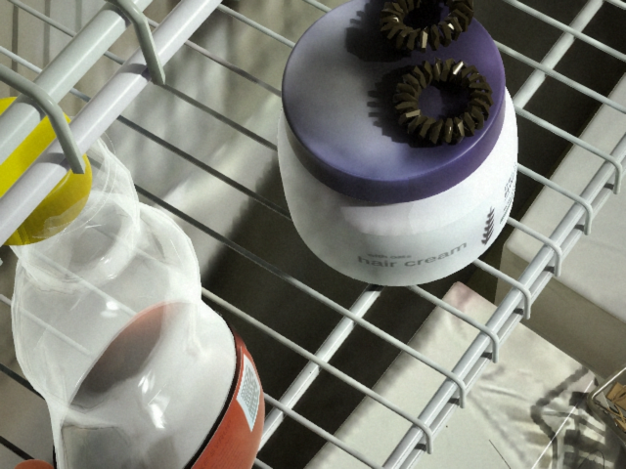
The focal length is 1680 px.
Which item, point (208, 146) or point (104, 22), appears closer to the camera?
point (104, 22)

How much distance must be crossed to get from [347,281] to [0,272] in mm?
617

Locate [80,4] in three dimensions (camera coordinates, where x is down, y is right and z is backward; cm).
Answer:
(-12.9, -13.0, -93.6)

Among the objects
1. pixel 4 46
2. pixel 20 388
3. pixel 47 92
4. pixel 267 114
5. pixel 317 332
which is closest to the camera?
pixel 47 92

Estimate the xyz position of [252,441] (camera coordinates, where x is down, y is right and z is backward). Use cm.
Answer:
(7.9, -2.3, -64.1)

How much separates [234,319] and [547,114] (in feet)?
2.134

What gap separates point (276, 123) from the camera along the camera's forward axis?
125.3 cm

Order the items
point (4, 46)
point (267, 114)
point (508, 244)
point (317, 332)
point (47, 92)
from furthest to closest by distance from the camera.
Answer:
point (317, 332) → point (267, 114) → point (508, 244) → point (4, 46) → point (47, 92)

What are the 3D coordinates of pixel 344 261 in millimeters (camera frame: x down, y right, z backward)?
(11, 13, -696)

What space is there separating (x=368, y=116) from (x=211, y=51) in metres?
0.463

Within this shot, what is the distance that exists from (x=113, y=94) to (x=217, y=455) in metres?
0.296

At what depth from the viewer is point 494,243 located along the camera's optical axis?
1988 mm

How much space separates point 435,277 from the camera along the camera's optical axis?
2.304 ft

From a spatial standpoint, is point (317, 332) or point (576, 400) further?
point (317, 332)

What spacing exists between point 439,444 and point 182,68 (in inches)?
12.19

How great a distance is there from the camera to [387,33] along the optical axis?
2.171 ft

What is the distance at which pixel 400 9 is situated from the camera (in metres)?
0.665

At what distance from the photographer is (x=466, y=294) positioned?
969 millimetres

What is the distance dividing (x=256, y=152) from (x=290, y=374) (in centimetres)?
38.0

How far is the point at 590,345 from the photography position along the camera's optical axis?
100.3 cm

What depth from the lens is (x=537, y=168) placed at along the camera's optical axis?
1985 mm

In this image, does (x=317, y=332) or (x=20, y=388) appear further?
(x=317, y=332)

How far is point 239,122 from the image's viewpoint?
1196 millimetres
